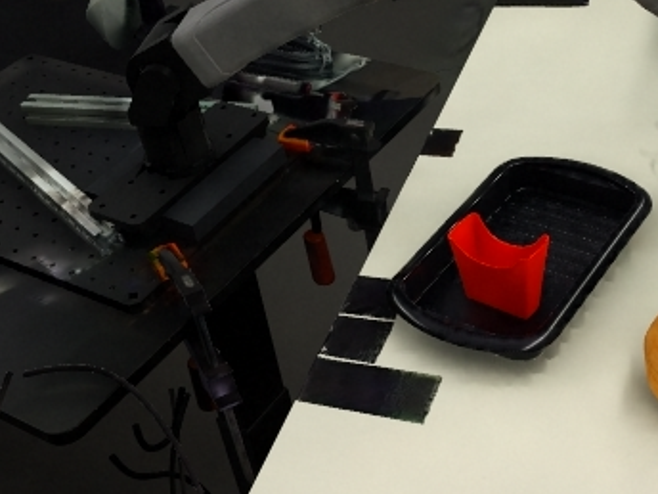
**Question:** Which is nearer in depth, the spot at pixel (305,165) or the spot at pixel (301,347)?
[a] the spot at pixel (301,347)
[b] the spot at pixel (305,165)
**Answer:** b

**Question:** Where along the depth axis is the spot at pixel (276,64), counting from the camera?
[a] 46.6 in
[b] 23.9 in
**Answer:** a

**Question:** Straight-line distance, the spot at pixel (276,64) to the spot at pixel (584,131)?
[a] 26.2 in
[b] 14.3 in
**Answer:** b

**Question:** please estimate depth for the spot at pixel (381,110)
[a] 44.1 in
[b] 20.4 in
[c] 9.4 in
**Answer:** a

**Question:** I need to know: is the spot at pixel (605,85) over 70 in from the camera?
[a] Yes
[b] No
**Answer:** b

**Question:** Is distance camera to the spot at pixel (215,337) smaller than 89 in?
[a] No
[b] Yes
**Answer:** b

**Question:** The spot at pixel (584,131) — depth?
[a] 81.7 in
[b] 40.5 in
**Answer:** b

